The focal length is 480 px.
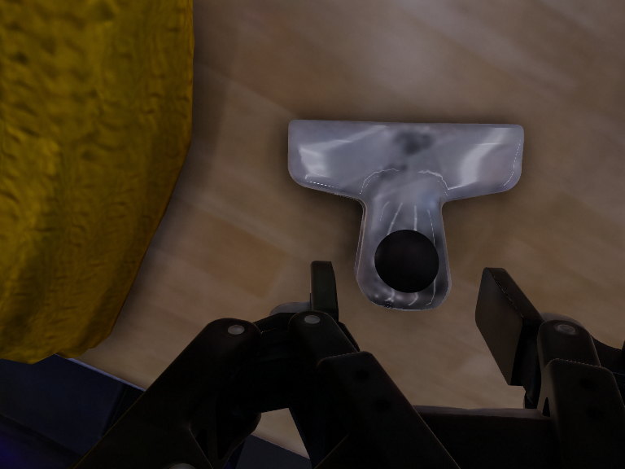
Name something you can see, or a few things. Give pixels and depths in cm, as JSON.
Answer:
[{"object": "clip", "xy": [398, 155], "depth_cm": 17.8}]

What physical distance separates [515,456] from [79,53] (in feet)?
0.483

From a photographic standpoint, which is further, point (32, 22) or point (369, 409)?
point (32, 22)

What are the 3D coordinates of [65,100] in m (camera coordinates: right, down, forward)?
(-0.074, -0.040, 0.145)

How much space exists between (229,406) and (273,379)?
0.041ft

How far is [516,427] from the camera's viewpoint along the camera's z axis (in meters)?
0.091

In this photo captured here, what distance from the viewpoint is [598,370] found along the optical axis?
0.321 ft

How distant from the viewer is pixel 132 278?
0.651 feet

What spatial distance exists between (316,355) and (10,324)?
0.132 meters

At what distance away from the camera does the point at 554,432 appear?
0.087 metres

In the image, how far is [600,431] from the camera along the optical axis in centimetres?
8.1

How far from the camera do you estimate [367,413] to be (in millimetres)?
84

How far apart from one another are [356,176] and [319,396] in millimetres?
96

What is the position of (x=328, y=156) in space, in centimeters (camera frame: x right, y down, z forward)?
(0.6, -2.9, 18.0)

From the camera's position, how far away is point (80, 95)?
14.6cm

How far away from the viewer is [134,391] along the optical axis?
0.369 m

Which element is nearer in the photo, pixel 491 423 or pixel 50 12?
pixel 491 423

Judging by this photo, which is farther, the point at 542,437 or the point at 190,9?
the point at 190,9
